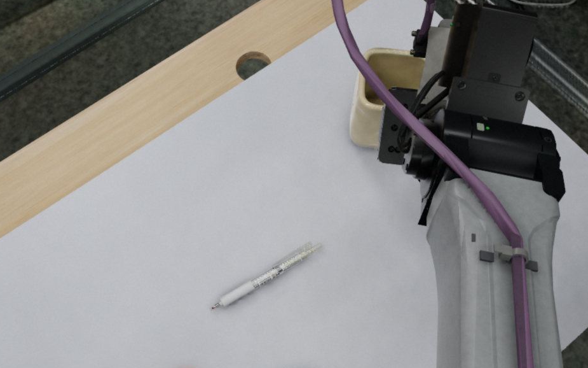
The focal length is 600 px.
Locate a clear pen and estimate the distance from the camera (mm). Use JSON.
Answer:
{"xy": [268, 276], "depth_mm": 681}

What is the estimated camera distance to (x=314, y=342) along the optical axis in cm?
66.6

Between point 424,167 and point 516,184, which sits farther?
point 424,167

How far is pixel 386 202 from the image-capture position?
72.9 cm

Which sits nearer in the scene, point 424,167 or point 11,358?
point 424,167

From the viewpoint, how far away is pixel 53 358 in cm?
65.5

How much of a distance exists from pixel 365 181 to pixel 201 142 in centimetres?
21.1

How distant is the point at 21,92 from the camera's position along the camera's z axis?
1.519m

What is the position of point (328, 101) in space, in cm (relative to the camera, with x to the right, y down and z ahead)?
(4.6, -10.8, 77.8)

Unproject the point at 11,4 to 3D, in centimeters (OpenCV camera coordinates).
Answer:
(-77.5, -49.3, 162.4)

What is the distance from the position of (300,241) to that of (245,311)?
10.4 centimetres

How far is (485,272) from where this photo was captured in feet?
0.935

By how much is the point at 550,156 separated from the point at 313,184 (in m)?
0.413

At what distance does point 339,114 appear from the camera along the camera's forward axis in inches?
30.37

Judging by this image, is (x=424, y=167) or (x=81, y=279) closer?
(x=424, y=167)

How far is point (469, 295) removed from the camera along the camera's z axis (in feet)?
0.911

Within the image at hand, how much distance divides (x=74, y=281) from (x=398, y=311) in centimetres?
37.5

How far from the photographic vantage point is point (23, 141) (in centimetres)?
146.7
